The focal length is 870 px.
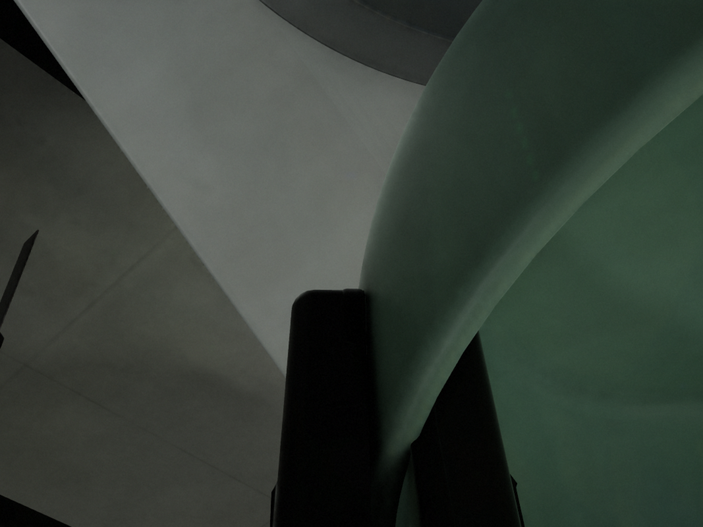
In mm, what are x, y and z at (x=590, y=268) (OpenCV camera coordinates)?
(33, 1, 120)

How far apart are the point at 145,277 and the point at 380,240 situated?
128.5cm

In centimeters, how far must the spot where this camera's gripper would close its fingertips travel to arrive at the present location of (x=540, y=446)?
5.3

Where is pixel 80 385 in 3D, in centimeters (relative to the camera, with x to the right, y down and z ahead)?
(-45.6, 20.6, 145.7)

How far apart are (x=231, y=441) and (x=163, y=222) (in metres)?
0.50

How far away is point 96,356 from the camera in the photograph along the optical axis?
4.648 feet

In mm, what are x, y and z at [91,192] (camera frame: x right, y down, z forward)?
(-366, -100, 1216)

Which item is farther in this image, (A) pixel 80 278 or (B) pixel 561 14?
(A) pixel 80 278

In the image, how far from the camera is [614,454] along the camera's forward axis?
0.446 feet

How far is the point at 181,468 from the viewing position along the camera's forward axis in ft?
5.30

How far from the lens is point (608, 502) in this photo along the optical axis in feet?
0.43

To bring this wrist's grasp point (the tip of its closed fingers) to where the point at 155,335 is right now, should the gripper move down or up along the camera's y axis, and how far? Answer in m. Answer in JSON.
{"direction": "down", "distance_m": 0.106}

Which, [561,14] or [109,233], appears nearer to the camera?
[561,14]

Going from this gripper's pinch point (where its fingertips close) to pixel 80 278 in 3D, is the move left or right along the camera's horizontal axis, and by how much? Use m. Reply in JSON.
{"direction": "left", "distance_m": 0.414}

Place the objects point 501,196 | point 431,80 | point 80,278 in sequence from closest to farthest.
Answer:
1. point 501,196
2. point 431,80
3. point 80,278

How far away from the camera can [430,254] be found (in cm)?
6.3

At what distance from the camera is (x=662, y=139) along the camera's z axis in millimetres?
108

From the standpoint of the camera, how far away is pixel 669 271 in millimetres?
122

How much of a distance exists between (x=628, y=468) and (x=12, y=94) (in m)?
1.11

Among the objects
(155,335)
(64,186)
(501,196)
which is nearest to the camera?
(501,196)

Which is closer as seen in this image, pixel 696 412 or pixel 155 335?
pixel 696 412

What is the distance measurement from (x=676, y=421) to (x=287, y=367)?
0.295ft

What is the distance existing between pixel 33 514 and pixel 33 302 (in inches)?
35.42

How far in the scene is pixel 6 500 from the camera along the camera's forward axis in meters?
0.48

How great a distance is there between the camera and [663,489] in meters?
0.14

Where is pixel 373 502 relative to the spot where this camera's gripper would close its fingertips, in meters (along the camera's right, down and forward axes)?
(-0.001, 0.008, -0.019)
